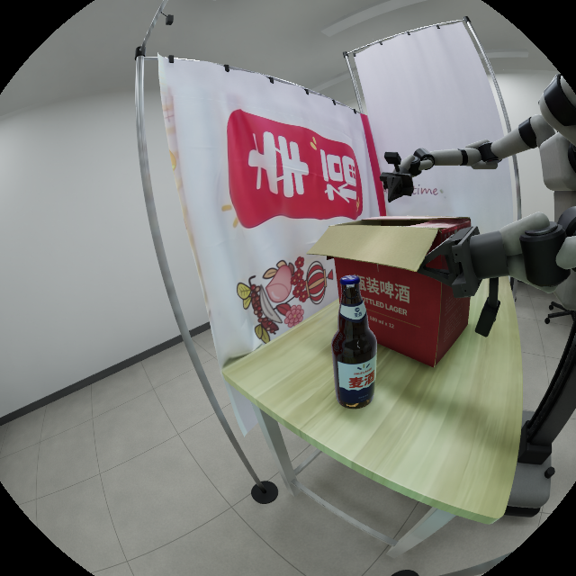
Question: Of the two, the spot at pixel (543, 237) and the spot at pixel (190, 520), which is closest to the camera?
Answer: The spot at pixel (543, 237).

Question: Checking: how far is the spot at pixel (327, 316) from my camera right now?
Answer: 71.2 cm.

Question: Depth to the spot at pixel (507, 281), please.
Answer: 66.0 cm.

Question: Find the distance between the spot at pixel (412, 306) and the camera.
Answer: 41.1 cm.

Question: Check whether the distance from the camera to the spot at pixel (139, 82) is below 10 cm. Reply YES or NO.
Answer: NO.

